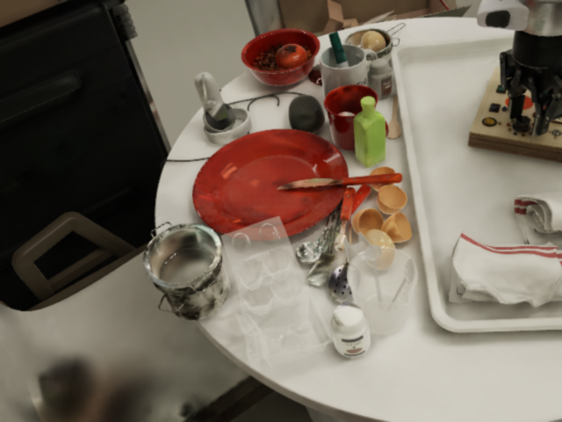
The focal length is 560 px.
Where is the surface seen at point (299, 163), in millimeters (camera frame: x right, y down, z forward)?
(32, -80, 951)

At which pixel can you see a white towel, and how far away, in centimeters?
[540,267], 66.4 centimeters

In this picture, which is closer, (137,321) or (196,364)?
(196,364)

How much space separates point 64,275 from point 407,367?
2.786ft

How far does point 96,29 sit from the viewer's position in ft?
3.707

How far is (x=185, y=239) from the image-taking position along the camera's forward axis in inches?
30.66

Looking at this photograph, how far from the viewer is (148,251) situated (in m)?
0.740

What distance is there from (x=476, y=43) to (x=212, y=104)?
0.529 m

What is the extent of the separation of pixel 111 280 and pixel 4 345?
0.242 m

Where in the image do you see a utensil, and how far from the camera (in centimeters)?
(341, 236), 80.9 centimeters

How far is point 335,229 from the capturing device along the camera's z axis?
837 mm

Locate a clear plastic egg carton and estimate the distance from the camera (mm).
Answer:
[300,326], 717 mm

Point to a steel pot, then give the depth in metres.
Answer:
(203, 309), 0.754 metres

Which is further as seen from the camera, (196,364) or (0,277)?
(0,277)

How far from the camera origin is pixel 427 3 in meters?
1.592

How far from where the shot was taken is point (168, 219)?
91.7 centimetres

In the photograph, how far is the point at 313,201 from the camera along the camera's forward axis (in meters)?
0.884

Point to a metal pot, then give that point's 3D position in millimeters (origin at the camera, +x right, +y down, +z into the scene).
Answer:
(194, 251), at (-123, 57, 789)

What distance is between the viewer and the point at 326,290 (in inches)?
30.44

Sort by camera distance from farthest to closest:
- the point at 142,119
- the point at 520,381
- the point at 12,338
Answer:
1. the point at 142,119
2. the point at 12,338
3. the point at 520,381

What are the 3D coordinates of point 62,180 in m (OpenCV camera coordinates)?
(-0.501, -0.070, 1.278)

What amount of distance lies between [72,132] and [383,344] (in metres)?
0.857

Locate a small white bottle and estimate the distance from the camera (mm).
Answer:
(343,340), 667 mm
